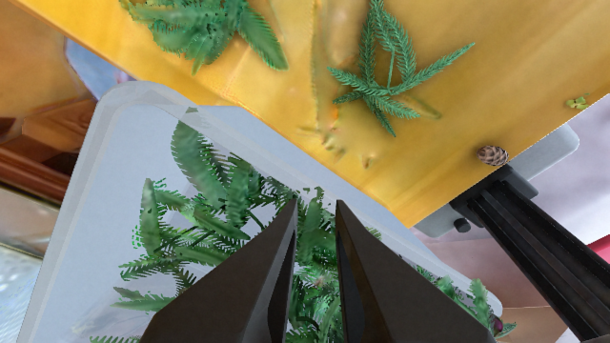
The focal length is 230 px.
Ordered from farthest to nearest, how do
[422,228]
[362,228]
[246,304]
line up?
[422,228]
[362,228]
[246,304]

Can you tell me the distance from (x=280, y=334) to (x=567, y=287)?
0.531m

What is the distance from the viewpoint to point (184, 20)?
0.162m

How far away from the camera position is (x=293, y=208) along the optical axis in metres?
0.099

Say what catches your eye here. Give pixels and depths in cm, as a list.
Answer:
- brown pine cone [498,156]: 23.7 cm
- bushy green branch [196,38]: 18.4 cm

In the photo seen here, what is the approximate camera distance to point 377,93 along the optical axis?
0.215m

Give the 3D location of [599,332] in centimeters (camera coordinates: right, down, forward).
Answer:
(41.4, 22.7, 31.9)

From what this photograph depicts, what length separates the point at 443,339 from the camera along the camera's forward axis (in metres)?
0.039

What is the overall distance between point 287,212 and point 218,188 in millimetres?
65

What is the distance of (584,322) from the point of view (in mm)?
325

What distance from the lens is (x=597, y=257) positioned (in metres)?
0.356

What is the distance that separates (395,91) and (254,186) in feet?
0.518

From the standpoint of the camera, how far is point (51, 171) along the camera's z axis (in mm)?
327

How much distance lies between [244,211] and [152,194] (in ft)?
0.214

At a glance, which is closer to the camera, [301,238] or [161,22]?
[301,238]

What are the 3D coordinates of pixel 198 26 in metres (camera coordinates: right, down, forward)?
(-0.084, -0.114, 0.178)

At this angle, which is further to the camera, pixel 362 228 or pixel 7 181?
pixel 7 181

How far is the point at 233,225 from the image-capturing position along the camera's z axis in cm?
14.5
